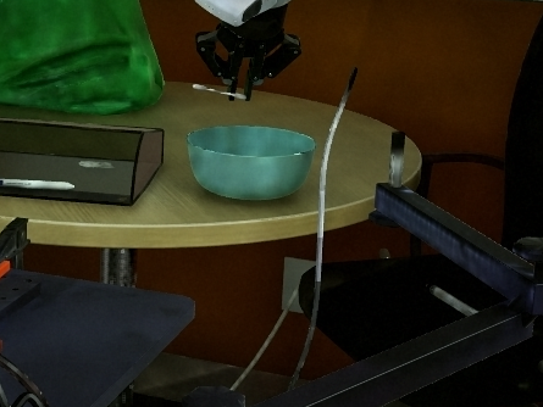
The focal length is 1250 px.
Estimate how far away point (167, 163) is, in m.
1.754
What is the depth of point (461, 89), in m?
2.361
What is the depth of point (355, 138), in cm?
195.8
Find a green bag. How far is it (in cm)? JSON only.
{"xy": [59, 20], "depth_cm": 195.7}
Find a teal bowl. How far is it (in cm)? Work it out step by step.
Location: (245, 157)
Edge pixels: (190, 162), (312, 162)
Size in the image = 312 - 190 = 122 px
Actual size ≈ 15.5 cm
Distance from the camera = focal length · actual size / size in the image = 1250 · 15.5 / 122 = 158.8 cm
